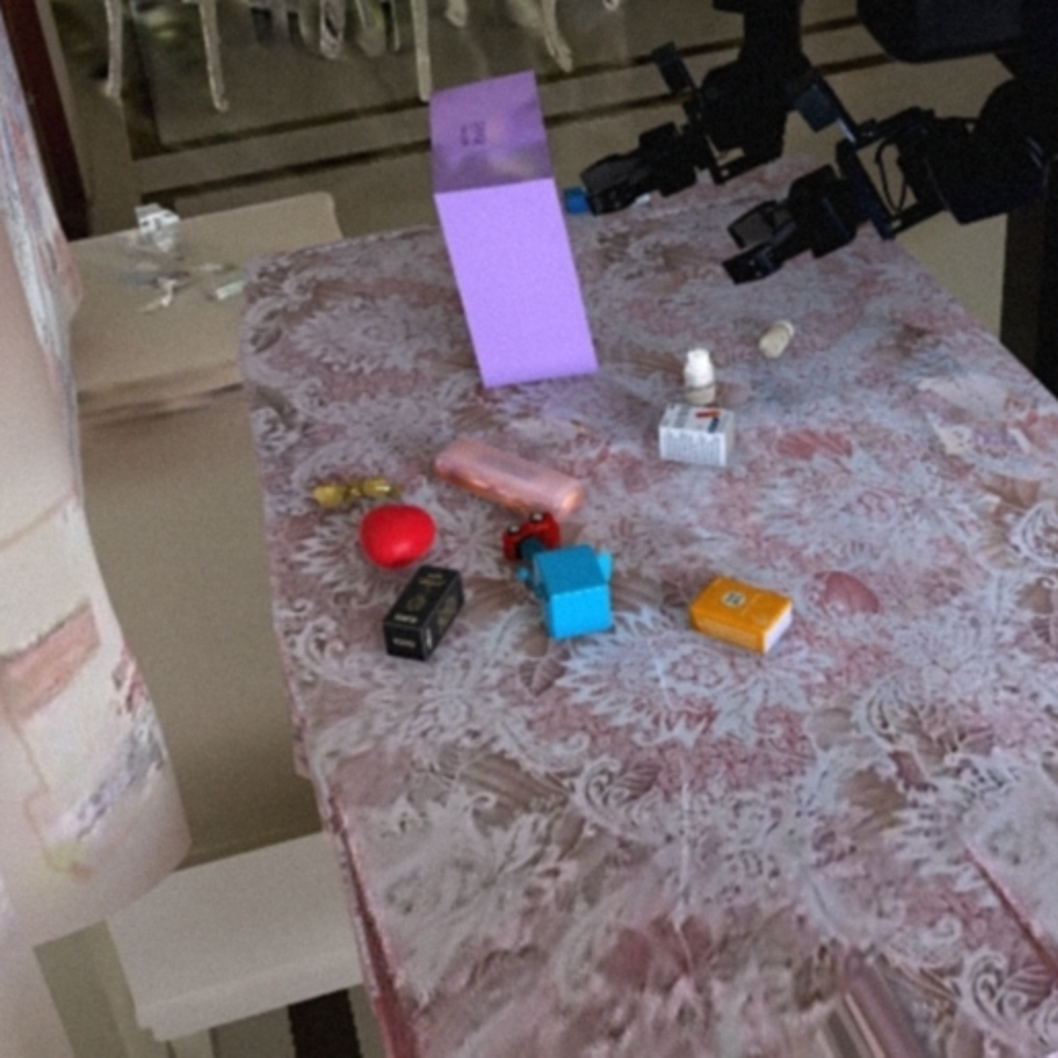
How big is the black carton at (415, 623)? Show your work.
Real span ≈ 9.4 cm
Endpoints: (394, 656), (452, 569)
Span in the image = √((452 - 394)² + (656 - 569)²) = 105 px
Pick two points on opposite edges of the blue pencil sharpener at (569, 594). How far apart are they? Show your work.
Real span ≈ 7.9 cm
Endpoints: (560, 548), (577, 634)
Span in the image = √((577 - 560)² + (634 - 548)²) = 88 px
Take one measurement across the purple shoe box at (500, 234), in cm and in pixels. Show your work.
Real span ≈ 12.3 cm
Endpoints: (448, 246), (564, 220)
Span in the image = √((564 - 448)² + (246 - 220)²) = 119 px
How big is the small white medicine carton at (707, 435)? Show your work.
Real span ≈ 7.7 cm
Endpoints: (659, 430), (735, 439)
Span in the image = √((735 - 659)² + (439 - 430)²) = 77 px
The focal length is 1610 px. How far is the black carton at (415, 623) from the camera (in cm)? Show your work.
Depth = focal length × real span / span in the image = 1610 × 9.4 / 105 = 144.1 cm
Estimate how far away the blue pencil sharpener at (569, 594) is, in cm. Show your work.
Depth = focal length × real span / span in the image = 1610 × 7.9 / 88 = 144.5 cm
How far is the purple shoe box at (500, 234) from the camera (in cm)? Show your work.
Depth = focal length × real span / span in the image = 1610 × 12.3 / 119 = 166.4 cm
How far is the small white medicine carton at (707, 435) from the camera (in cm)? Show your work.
Depth = focal length × real span / span in the image = 1610 × 7.7 / 77 = 161.0 cm
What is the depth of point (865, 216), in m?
1.539
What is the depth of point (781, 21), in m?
1.980
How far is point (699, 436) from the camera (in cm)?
158.1
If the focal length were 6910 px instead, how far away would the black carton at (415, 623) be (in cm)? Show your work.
Depth = focal length × real span / span in the image = 6910 × 9.4 / 105 = 618.6 cm
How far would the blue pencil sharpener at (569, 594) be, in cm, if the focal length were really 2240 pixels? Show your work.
Depth = focal length × real span / span in the image = 2240 × 7.9 / 88 = 201.1 cm
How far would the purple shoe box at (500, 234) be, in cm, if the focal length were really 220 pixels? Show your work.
Depth = focal length × real span / span in the image = 220 × 12.3 / 119 = 22.7 cm
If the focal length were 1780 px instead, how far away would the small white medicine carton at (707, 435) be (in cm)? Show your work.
Depth = focal length × real span / span in the image = 1780 × 7.7 / 77 = 178.0 cm
